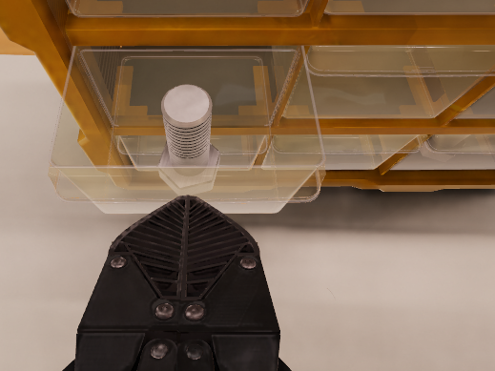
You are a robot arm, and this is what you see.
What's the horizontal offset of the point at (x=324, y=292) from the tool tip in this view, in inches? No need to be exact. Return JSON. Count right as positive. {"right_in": 5}
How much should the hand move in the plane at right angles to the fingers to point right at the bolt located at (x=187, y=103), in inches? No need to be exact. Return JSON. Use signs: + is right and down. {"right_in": 0, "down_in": -2}
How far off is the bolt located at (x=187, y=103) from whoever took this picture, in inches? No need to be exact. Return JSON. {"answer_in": 6}
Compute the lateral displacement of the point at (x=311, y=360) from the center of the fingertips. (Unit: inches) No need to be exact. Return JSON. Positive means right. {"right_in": 4}
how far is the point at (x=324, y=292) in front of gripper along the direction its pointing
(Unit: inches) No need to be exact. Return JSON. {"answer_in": 5}
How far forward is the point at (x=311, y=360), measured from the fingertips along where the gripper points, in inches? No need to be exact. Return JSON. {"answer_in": 3}
